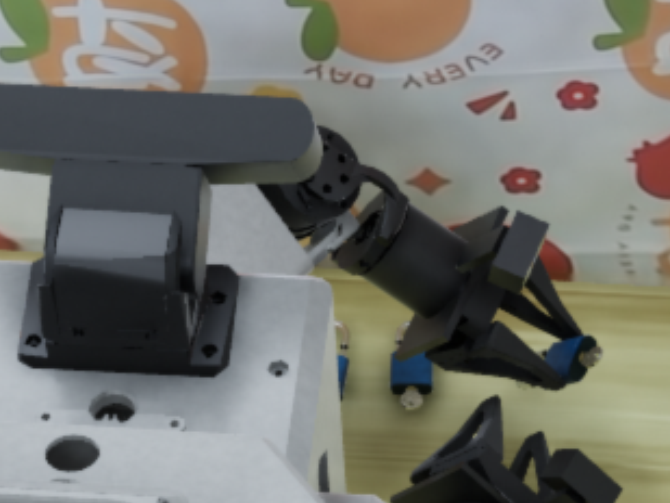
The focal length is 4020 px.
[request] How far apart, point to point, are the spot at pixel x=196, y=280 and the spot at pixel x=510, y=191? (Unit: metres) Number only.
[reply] 0.9
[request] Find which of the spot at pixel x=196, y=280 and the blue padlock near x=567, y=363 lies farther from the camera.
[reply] blue padlock near x=567, y=363
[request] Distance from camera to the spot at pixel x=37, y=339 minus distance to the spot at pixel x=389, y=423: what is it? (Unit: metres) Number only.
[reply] -0.8
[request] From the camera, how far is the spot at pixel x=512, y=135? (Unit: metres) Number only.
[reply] 2.7
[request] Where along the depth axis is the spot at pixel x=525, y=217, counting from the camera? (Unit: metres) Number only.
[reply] 2.5
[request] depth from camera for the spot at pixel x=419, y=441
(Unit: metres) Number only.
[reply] 2.7
